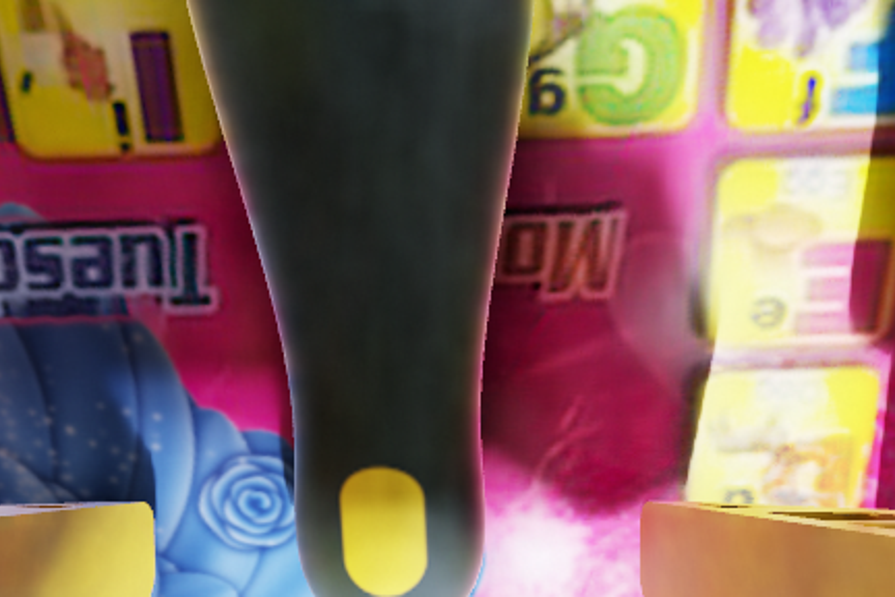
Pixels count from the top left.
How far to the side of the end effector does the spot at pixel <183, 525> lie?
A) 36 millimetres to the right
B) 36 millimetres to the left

B) 36 millimetres to the left

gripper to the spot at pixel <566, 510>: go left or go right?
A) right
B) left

A) right

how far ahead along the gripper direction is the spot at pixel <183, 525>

10 millimetres

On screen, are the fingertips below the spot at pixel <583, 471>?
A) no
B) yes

B) yes

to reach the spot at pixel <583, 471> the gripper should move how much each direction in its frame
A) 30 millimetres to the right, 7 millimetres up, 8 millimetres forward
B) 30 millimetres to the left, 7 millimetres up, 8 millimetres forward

A) 30 millimetres to the right, 7 millimetres up, 8 millimetres forward

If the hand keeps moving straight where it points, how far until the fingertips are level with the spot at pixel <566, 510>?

10 millimetres

